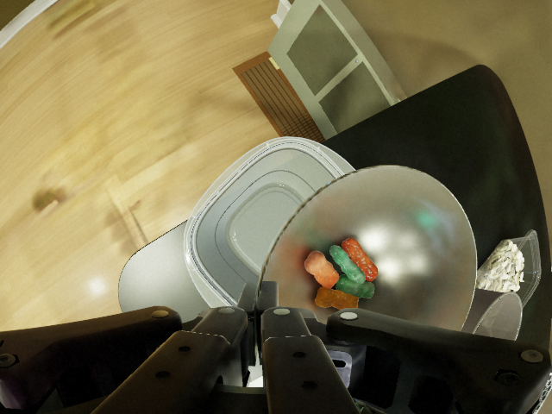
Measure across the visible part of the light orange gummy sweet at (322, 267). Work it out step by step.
True size ≈ 1.3 cm
Edges: (313, 276), (329, 262)
Size in the image = √((329 - 313)² + (276 - 262)²) = 21 px
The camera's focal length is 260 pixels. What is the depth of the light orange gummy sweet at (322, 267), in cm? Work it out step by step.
Distance = focal length × true size / size in the image = 260 × 1.3 / 21 = 16.1 cm
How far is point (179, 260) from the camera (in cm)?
28.7
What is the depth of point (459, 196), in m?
0.348
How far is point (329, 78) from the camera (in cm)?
85.3
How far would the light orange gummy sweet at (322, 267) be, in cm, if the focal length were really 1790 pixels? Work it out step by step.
Distance = focal length × true size / size in the image = 1790 × 1.3 / 21 = 110.8 cm
